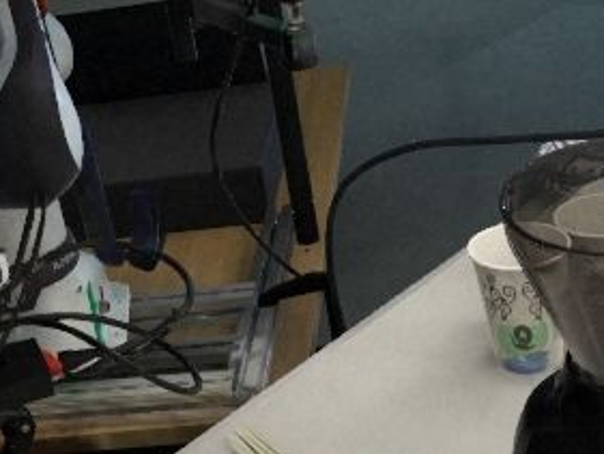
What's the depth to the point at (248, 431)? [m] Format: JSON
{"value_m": 1.07}

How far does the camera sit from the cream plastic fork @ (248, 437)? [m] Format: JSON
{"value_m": 1.07}

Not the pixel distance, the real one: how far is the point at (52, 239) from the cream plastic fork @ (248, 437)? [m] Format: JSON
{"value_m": 0.38}

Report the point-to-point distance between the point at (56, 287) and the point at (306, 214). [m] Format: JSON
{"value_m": 0.43}

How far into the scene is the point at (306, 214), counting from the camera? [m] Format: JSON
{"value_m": 1.66}

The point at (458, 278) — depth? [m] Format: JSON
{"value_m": 1.28}

